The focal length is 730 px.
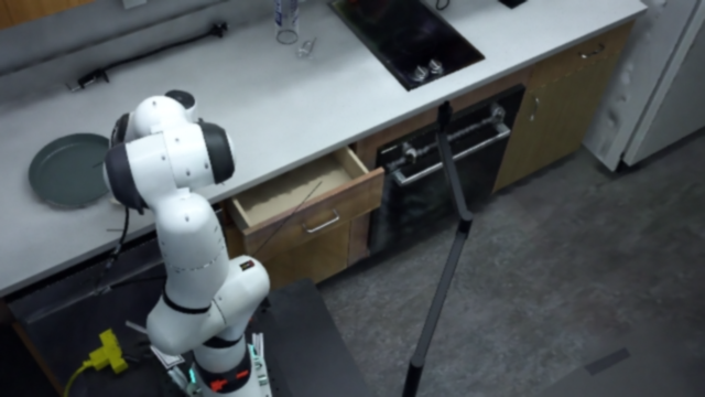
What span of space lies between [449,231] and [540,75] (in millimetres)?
775

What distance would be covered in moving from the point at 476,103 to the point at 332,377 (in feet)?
3.688

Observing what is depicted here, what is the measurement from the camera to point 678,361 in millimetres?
2697

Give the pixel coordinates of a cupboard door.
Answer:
(541,135)

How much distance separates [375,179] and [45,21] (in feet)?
3.397

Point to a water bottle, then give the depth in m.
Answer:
(284, 34), 2.337 m

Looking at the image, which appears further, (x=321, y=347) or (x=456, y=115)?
(x=456, y=115)

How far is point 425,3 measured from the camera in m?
2.531

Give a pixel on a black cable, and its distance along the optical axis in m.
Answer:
(83, 82), 2.209 m

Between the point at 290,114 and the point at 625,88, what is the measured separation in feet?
5.066

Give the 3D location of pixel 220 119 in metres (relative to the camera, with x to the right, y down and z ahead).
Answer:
(-0.391, -0.234, 2.156)

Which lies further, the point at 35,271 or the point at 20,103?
the point at 20,103

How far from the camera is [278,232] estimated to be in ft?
6.656

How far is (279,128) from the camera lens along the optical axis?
2145mm

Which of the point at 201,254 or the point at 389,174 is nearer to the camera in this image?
the point at 201,254

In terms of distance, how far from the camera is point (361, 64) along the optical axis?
2332 millimetres

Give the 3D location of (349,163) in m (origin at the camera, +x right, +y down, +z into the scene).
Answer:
(-0.008, -0.106, 2.209)

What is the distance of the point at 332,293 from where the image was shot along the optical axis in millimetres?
2804

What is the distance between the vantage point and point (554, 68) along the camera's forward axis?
101.20 inches

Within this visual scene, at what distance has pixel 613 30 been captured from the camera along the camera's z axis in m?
2.606
